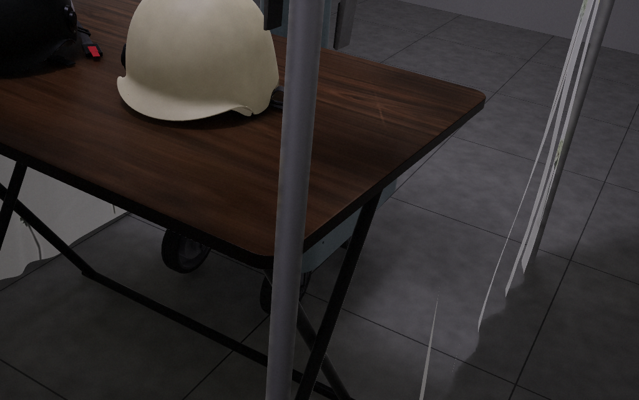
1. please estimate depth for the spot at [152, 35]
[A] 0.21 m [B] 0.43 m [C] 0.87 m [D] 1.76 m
[C] 0.87 m
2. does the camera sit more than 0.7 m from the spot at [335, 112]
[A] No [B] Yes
[B] Yes
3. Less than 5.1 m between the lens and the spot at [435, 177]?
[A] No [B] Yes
[B] Yes
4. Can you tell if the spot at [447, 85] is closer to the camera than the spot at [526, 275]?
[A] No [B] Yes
[B] Yes
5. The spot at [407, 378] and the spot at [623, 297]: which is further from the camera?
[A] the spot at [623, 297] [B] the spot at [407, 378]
[A] the spot at [623, 297]
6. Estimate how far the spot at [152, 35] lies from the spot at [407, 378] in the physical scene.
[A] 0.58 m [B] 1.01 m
[B] 1.01 m
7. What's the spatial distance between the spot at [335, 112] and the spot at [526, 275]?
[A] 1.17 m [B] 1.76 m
[A] 1.17 m
